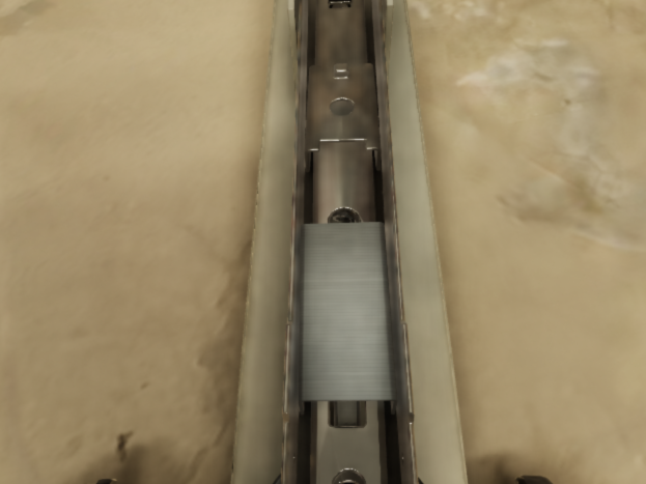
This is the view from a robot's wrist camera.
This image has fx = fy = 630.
### camera-to-surface at 471,119 minus camera-to-staples at pixel 354,291?
5.1 cm.

### What's the depth of the surface at 403,390 in this frame?
7.7 cm.

### How far does the surface at 410,407 lie from the point of view of this shot?
7.4 cm.

### In the actual world, the staples at pixel 354,291 are how far from the surface at 303,396?
1.7 cm.

### Estimate how far from the lens the surface at 481,385 is.
11.2 cm.

### Please identify which of the surface at 132,68 and the surface at 203,236 is nearest the camera.
The surface at 203,236.

### Would you say the surface at 303,396 lies more than 17 cm from where the camera is? Answer yes or no.
No.

